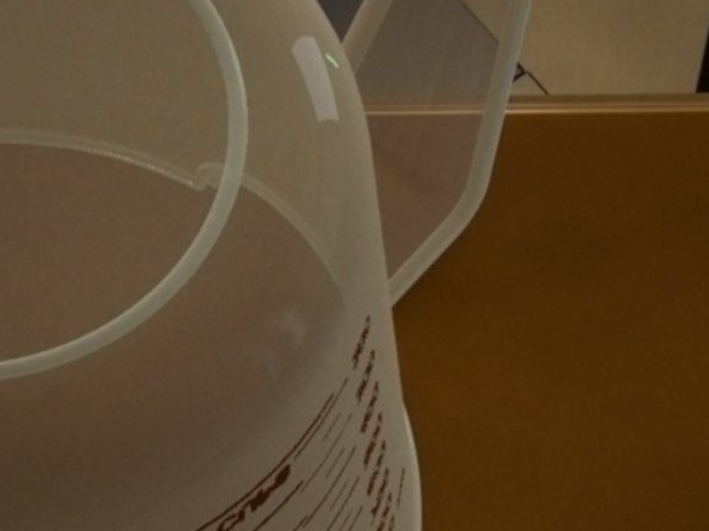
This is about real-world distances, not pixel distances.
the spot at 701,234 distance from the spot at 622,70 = 1022 mm
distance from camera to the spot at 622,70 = 1690 mm
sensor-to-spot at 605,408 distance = 657 mm
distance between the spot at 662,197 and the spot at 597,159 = 12 mm
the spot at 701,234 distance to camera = 672 mm
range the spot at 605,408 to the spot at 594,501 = 16 mm
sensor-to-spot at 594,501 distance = 650 mm
